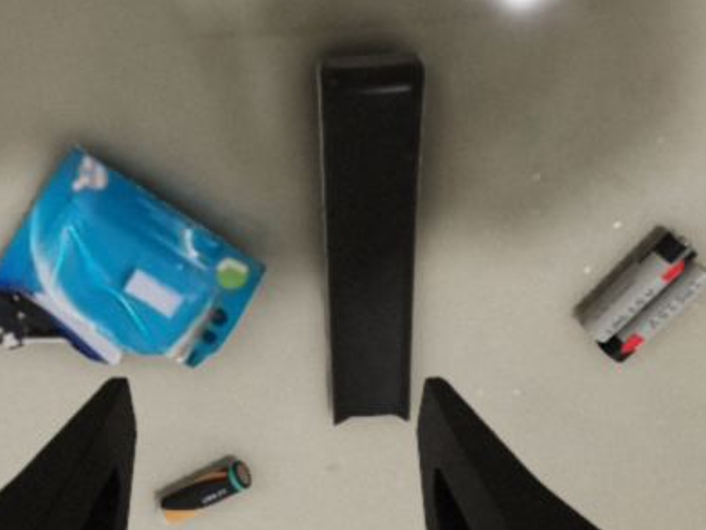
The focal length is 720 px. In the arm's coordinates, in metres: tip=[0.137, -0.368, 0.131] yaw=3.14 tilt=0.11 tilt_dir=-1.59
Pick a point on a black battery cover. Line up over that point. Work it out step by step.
Black battery cover: at (353, 139)
Going straight down, the gripper lands at: (278, 111)
Offset right in the image: about 0.025 m
Offset up in the image: about -0.004 m
Image right, in the arm's axes = (cos(yaw), sin(yaw)) = (cos(3.14), sin(3.14)) = (-1.000, 0.002)
Image up, in the arm's axes = (-sin(yaw), cos(yaw)) = (-0.002, -1.000)
Move = offset right * image right + offset up * image up = 0.025 * (-1.000, 0.002) + (-0.004) * (-0.002, -1.000) = (-0.025, 0.004) m
New position = tip + move = (0.137, -0.368) + (-0.025, 0.004) = (0.112, -0.364) m
Distance to move = sqrt((-0.025)^2 + 0.004^2) = 0.025 m
Lined up to begin with (within 0.02 m)? 0.025 >= 0.02, so no
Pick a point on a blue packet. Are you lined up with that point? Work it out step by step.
Blue packet: at (195, 285)
Going straight down, the gripper lands at: (278, 111)
Offset right in the image: about -0.032 m
Offset up in the image: about -0.062 m
Image right, in the arm's axes = (cos(yaw), sin(yaw)) = (cos(3.14), sin(3.14)) = (-1.000, 0.002)
Image up, in the arm's axes = (-sin(yaw), cos(yaw)) = (-0.002, -1.000)
Move = offset right * image right + offset up * image up = -0.032 * (-1.000, 0.002) + (-0.062) * (-0.002, -1.000) = (0.032, 0.062) m
New position = tip + move = (0.137, -0.368) + (0.032, 0.062) = (0.169, -0.306) m
Distance to move = sqrt(0.032^2 + 0.062^2) = 0.070 m
Lined up (within 0.02 m)? 0.070 >= 0.02, so no
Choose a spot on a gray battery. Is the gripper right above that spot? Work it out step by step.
Gray battery: at (654, 260)
Going straight down, the gripper lands at: (278, 111)
Offset right in the image: about 0.143 m
Offset up in the image: about -0.055 m
Image right, in the arm's axes = (cos(yaw), sin(yaw)) = (cos(3.14), sin(3.14)) = (-1.000, 0.002)
Image up, in the arm's axes = (-sin(yaw), cos(yaw)) = (-0.002, -1.000)
Move = offset right * image right + offset up * image up = 0.143 * (-1.000, 0.002) + (-0.055) * (-0.002, -1.000) = (-0.143, 0.055) m
New position = tip + move = (0.137, -0.368) + (-0.143, 0.055) = (-0.006, -0.313) m
Distance to move = sqrt((-0.143)^2 + 0.055^2) = 0.153 m
Lined up (within 0.02 m)? 0.153 >= 0.02, so no
